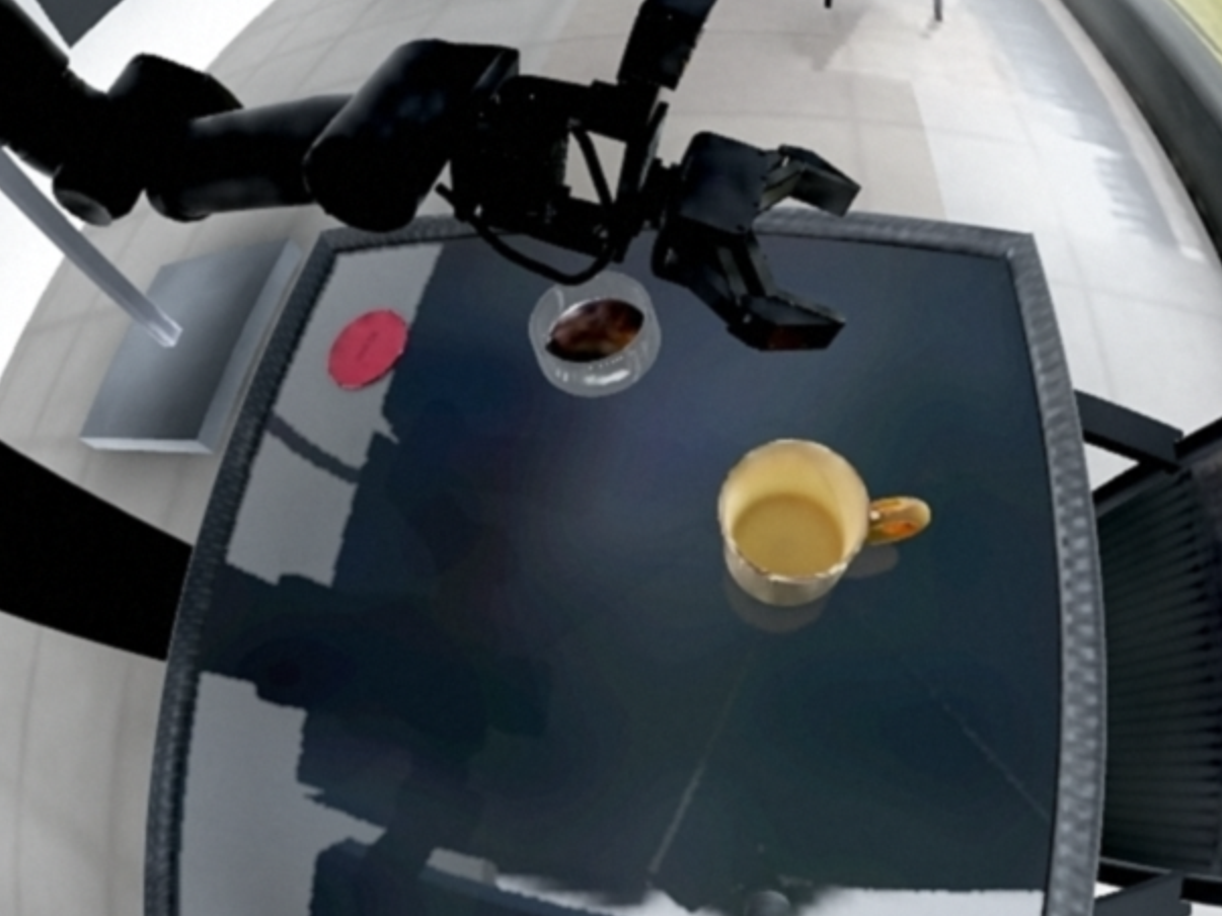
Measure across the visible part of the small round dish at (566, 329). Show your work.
Physical span ≈ 9.9 cm
Opposite edges: (537, 354), (654, 315)
Span in pixels = sqrt((654 - 537)^2 + (354 - 315)^2) = 123 px
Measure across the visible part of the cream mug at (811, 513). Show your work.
Physical span ≈ 9.4 cm
Opposite edges: (765, 444), (847, 567)
Span in pixels = sqrt((847 - 765)^2 + (567 - 444)^2) = 148 px
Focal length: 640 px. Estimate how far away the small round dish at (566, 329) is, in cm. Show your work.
Distance = focal length * physical span / span in pixels = 640 * 9.9 / 123 = 51.5 cm
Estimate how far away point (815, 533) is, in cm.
46.0
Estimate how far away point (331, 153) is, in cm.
27.4
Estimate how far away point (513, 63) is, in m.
0.311
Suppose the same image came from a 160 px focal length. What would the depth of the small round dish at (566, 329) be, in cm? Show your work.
Distance = focal length * physical span / span in pixels = 160 * 9.9 / 123 = 12.9 cm
